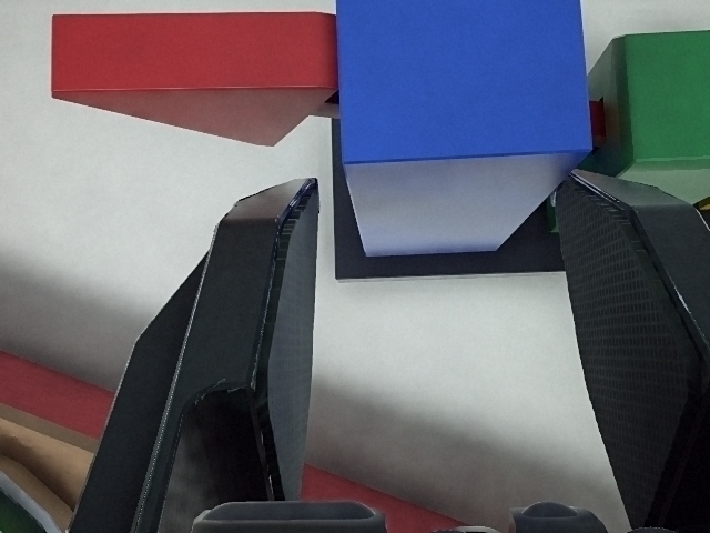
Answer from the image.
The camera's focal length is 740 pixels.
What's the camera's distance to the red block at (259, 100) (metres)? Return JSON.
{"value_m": 0.095}
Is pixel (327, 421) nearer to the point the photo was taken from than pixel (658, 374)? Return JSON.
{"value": false}
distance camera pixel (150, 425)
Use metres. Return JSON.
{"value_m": 0.069}
